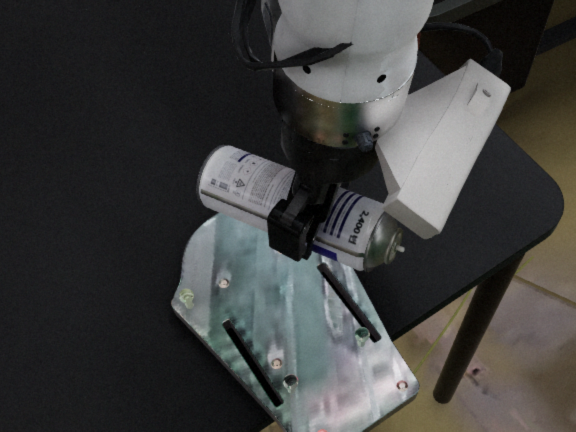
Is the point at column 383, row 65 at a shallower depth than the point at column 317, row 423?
Yes

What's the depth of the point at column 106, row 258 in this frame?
The point at column 106, row 258 is at a depth of 77.3 cm.

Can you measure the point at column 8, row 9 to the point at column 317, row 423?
The distance of the point at column 8, row 9 from the point at column 317, row 423 is about 70.0 cm.

